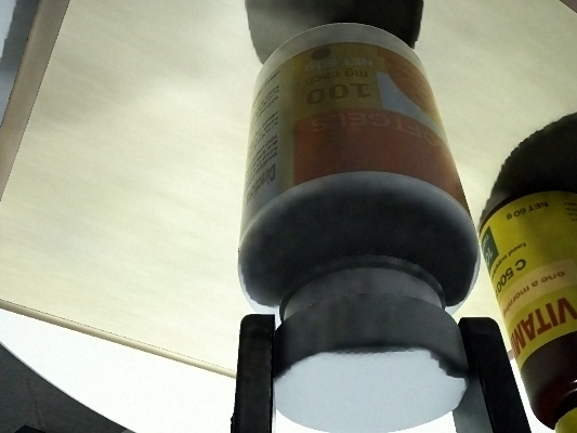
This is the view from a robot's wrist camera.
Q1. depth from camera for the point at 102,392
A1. approximately 49.1 cm

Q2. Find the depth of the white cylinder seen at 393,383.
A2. approximately 11.1 cm

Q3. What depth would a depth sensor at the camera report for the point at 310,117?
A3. approximately 13.7 cm

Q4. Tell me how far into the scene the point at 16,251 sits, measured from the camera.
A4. approximately 28.1 cm

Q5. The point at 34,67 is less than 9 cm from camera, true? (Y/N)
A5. N

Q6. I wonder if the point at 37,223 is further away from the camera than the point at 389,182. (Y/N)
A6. Y

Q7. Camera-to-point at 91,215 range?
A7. approximately 26.3 cm

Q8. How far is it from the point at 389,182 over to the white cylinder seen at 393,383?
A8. approximately 4.0 cm

